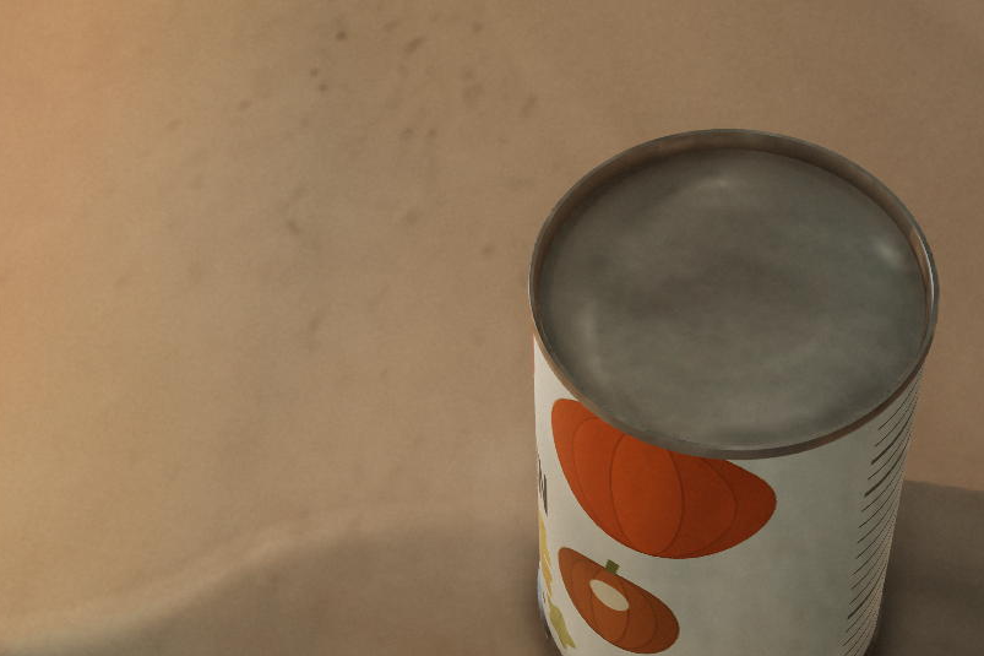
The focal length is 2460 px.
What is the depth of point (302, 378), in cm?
58.5
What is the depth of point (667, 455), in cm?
43.9
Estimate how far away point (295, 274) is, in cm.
60.4
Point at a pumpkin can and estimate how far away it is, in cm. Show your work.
Position in the image: (699, 400)
Edge pixels: (535, 435), (911, 435)
Span in pixels = 911 - 535 = 376 px
True span ≈ 7.1 cm
Depth = focal length * true span / span in pixels = 2460 * 7.1 / 376 = 46.5 cm
